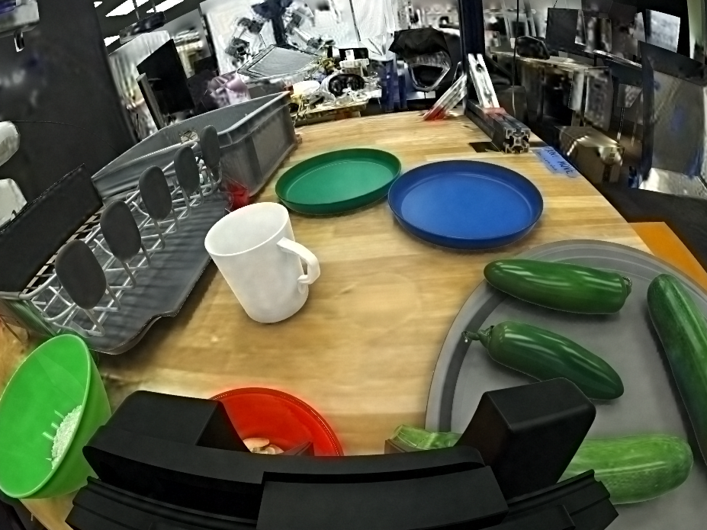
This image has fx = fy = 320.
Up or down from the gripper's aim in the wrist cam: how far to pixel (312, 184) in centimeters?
10.6 cm up.
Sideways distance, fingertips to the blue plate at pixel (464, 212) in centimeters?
13.9 cm right.
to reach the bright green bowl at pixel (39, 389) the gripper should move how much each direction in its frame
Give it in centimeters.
30.6 cm left; 4.6 cm down; 4.3 cm forward.
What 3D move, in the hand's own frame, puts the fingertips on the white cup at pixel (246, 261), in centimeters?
7.1 cm left; 6.5 cm up; 10.7 cm forward.
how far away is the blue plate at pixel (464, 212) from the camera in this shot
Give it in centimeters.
34.4 cm.
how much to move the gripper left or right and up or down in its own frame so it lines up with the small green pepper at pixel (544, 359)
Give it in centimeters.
12.4 cm right; 2.2 cm up.
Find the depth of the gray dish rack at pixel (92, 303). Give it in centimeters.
19.7 cm.
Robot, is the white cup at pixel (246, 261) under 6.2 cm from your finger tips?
Nope.
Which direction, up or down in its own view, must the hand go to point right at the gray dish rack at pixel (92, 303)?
Up.
